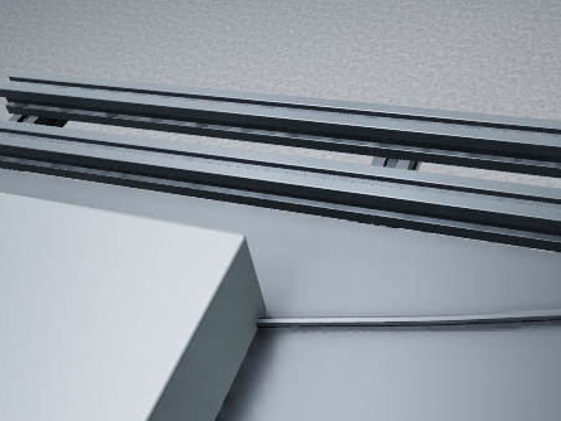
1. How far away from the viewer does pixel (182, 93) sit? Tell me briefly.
Relative to the camera, pixel (182, 93) sits at a depth of 0.609 metres.
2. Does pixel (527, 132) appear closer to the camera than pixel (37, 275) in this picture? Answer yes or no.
no
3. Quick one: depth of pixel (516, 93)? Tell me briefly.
Seen from the camera, pixel (516, 93) lies at a depth of 1.731 metres.
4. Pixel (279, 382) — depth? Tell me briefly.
The z-distance from the camera to pixel (279, 382) is 0.415 metres.
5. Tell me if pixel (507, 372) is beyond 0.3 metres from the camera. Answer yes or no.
yes
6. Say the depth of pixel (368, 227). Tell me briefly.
Seen from the camera, pixel (368, 227) lies at a depth of 0.492 metres.
